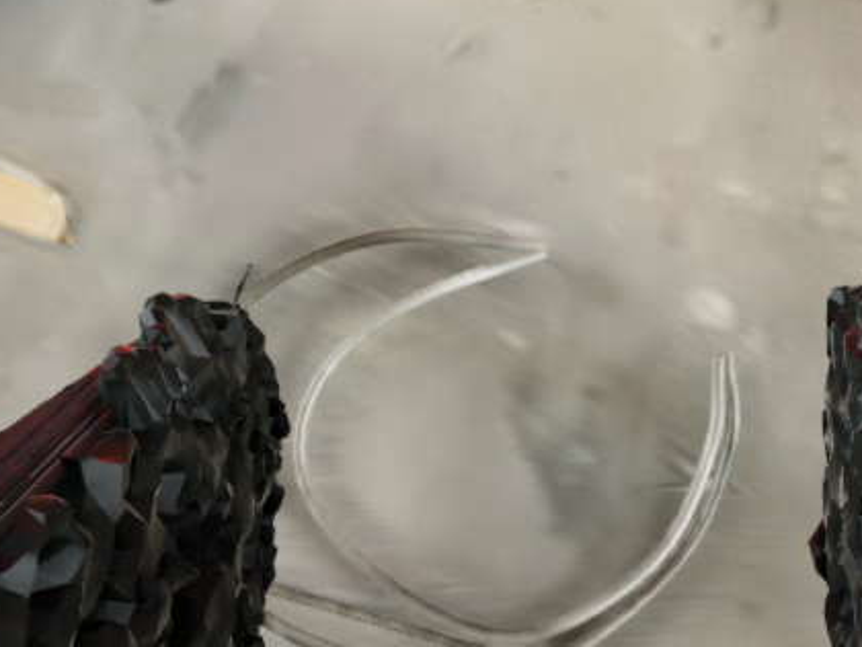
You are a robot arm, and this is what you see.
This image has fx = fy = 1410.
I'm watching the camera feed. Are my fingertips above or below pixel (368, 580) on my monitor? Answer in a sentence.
In the photo, the fingertips are above pixel (368, 580).
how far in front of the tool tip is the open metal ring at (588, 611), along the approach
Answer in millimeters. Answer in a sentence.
To be level with the open metal ring at (588, 611), the gripper must still advance 60 mm.
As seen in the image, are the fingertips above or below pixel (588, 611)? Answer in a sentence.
The fingertips appear above pixel (588, 611) in the image.
